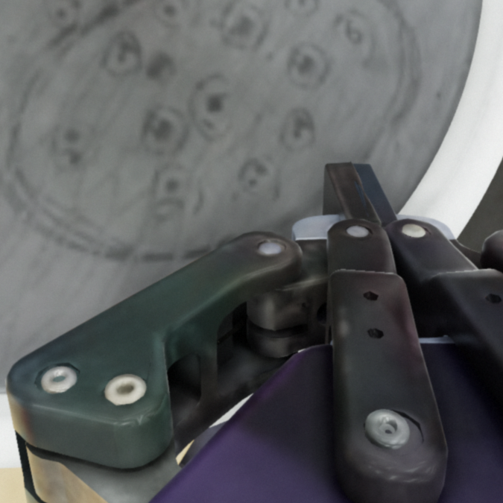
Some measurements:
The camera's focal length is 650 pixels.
How much approach distance remains between the fingertips and the surface at (115, 55) (cm)? A rough figure will do.
2 centimeters
left or right to line up w/ the surface at (115, 55)?
Left
how far is the surface at (290, 47) away from the gripper tips
(Unit: cm) A rough figure will do.
5 centimeters
Wrist camera view: which way, up or down, to aim the gripper at the surface at (115, 55)?
Up
